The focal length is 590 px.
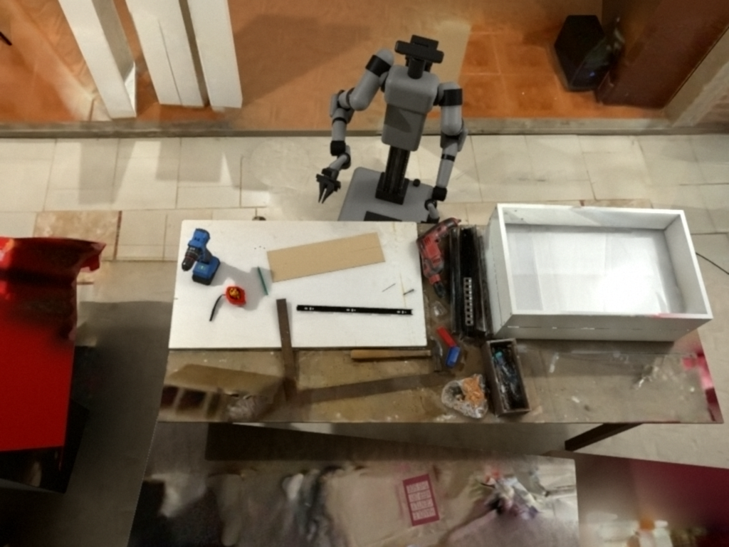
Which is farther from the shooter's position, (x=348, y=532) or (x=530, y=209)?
(x=530, y=209)

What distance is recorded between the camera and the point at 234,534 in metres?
2.085

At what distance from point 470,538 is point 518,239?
113.4 cm

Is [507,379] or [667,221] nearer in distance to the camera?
[507,379]

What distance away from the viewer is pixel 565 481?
88.73 inches

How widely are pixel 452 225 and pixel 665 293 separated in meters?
0.858

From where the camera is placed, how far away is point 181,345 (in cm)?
214.2

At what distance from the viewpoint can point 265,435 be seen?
2.239 metres

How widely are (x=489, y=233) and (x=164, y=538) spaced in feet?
5.381

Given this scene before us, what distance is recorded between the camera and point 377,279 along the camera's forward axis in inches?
91.28

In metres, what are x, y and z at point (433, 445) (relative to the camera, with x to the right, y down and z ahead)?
(0.268, 0.664, 2.274)

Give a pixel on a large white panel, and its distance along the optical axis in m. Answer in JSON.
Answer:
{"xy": [190, 331], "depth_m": 2.168}

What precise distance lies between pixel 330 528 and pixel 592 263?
1.408 metres

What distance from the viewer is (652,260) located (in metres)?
2.332

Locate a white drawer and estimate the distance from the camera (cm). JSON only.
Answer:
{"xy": [607, 334], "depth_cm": 224.7}

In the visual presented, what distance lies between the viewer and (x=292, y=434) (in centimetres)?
224.8

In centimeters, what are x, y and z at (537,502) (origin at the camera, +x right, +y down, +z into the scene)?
(65.2, 86.1, 221.3)

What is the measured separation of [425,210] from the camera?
318.8cm

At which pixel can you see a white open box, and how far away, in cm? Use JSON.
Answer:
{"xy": [598, 252], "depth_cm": 232.8}

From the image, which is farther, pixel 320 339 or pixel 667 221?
pixel 667 221

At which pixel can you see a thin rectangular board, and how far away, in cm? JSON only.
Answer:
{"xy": [302, 262], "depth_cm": 232.1}

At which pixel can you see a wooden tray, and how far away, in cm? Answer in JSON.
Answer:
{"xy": [509, 393], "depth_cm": 213.6}
